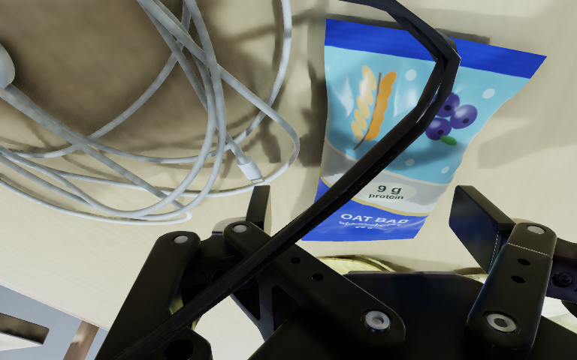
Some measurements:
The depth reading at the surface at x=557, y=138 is 16 cm.
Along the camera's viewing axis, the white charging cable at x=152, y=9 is 10 cm out.
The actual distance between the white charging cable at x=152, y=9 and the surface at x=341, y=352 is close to 10 cm.
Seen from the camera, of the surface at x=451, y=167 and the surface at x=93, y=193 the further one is the surface at x=93, y=193.
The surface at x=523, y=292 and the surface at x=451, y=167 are 8 cm apart.
